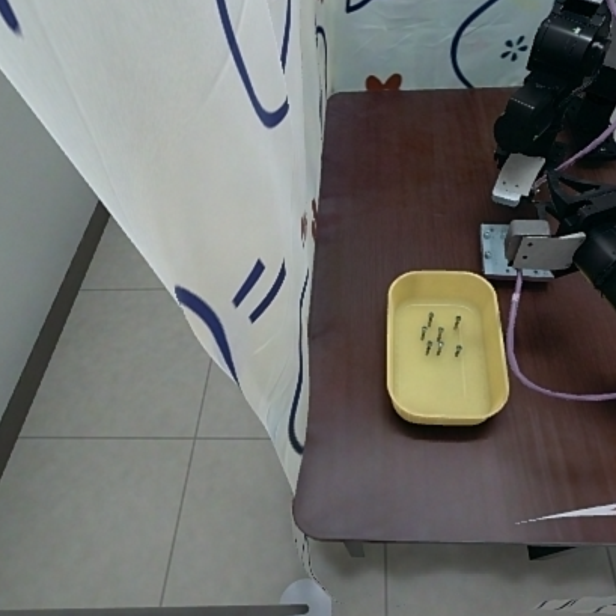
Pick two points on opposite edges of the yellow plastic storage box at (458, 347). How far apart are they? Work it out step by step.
Actual size ≈ 16.1 cm
Edges: (387, 347), (504, 347)
Size in pixels = 504 - 387 = 117 px
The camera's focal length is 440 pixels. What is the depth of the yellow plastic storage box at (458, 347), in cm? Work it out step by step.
Distance from the camera = focal length * actual size / size in pixels = 440 * 16.1 / 117 = 60.5 cm
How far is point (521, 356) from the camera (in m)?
0.67
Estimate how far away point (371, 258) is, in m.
0.78
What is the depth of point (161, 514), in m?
1.29
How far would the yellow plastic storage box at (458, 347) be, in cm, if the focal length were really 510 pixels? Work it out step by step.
Distance from the camera = focal length * actual size / size in pixels = 510 * 16.1 / 117 = 70.2 cm
